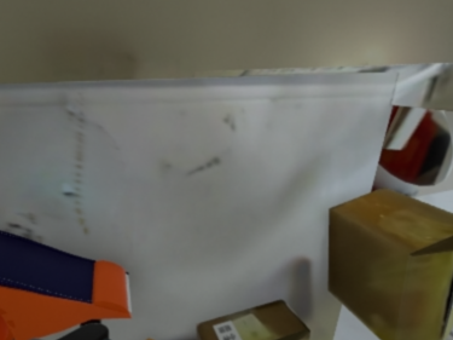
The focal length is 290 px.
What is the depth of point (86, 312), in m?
0.235
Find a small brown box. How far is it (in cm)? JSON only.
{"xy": [370, 258], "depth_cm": 30.9}
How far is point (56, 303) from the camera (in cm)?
22.4
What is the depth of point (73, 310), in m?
0.231
